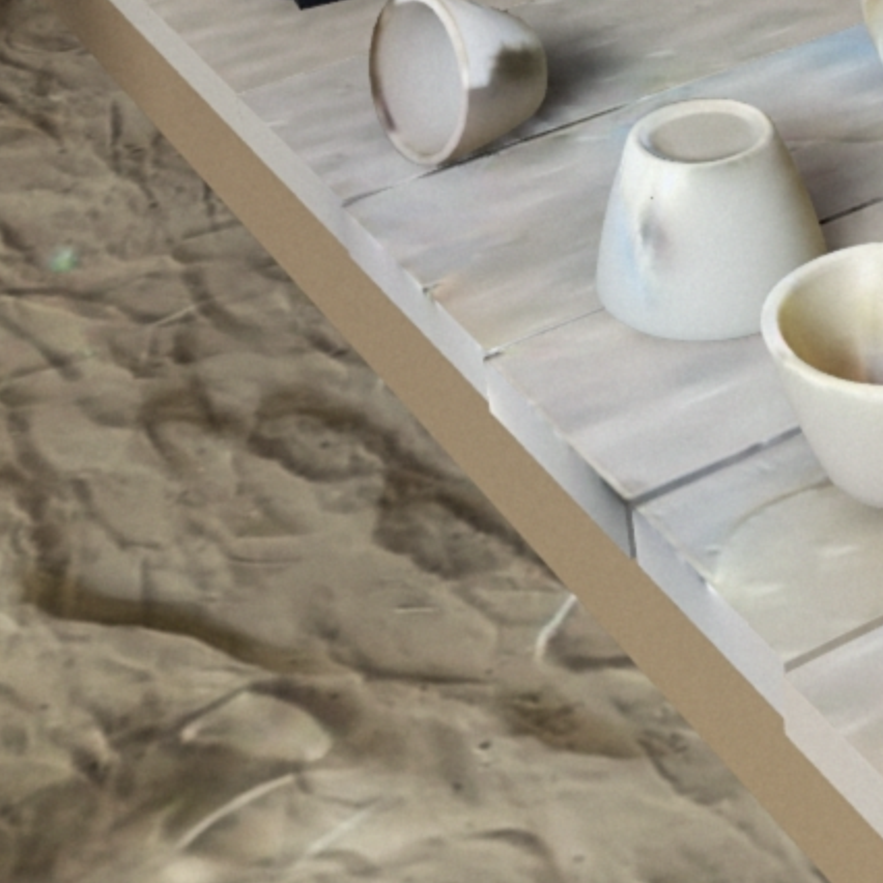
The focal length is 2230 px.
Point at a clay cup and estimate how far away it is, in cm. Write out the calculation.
Position in the image: (463, 83)
Opposite edges: (369, 77), (547, 77)
Apparent size = 547 - 369 = 178 px
True size ≈ 6.1 cm
Depth = focal length · true size / apparent size = 2230 · 6.1 / 178 = 76.4 cm
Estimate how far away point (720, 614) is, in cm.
55.3
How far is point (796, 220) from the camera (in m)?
0.643
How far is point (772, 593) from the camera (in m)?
0.549
